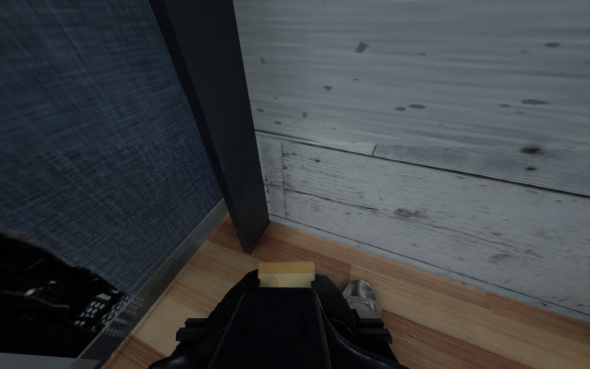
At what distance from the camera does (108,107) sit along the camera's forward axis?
0.407ft

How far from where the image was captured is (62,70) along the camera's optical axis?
0.102 meters

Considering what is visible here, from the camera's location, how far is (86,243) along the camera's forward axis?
0.131 meters

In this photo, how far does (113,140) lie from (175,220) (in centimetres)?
9.7

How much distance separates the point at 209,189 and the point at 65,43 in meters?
0.161

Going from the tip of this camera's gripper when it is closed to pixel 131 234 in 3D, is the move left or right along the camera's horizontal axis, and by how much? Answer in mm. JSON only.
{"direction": "left", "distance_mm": 137}

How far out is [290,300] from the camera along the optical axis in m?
0.061

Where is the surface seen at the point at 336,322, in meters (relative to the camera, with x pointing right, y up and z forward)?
(0.017, -0.057, 0.075)

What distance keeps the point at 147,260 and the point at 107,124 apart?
0.422 feet

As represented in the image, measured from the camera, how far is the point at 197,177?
213mm

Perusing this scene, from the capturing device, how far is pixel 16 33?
0.087 meters

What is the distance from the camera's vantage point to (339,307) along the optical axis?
87 mm

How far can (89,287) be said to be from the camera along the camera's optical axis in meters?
0.139

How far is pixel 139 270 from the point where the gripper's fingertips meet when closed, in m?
0.149

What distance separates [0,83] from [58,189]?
0.057m

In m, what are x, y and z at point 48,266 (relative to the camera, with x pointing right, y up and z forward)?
(-0.157, -0.052, 0.115)

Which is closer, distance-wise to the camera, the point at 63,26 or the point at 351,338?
the point at 351,338

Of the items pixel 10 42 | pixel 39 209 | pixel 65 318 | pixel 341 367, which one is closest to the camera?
pixel 341 367

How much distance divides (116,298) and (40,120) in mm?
149

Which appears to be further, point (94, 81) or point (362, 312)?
point (362, 312)

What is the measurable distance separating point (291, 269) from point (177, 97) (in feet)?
0.584

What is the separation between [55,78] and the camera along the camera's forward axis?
3.95 inches

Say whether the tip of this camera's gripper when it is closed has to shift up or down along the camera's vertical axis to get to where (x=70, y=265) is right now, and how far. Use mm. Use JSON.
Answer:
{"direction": "up", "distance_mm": 18}

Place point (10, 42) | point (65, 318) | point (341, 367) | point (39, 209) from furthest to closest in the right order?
point (65, 318) > point (39, 209) > point (10, 42) > point (341, 367)

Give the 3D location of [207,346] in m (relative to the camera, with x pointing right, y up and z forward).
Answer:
(-0.032, -0.059, 0.066)

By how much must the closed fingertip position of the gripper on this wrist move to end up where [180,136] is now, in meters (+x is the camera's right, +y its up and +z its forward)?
(-0.108, 0.120, 0.049)

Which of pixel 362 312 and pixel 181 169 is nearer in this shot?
pixel 362 312
